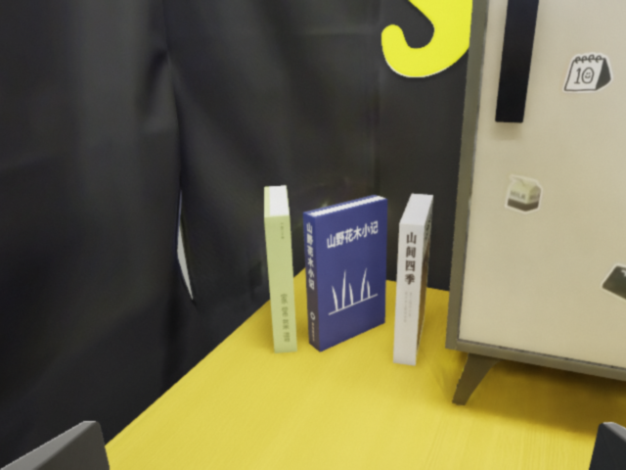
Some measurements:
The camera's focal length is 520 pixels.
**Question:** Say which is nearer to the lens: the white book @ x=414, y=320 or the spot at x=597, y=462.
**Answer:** the spot at x=597, y=462

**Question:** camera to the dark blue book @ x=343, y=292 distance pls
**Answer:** about 92.2 centimetres

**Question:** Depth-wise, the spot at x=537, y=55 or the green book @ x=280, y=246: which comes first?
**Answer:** the spot at x=537, y=55

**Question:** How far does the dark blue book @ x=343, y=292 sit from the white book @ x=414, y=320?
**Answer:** about 13.6 centimetres

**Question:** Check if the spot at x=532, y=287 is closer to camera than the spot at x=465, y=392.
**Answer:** yes

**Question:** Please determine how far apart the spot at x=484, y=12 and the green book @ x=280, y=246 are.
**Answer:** about 45.7 centimetres

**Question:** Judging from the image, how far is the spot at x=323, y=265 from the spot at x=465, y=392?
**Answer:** about 29.6 centimetres

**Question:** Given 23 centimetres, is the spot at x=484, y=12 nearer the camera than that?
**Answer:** no

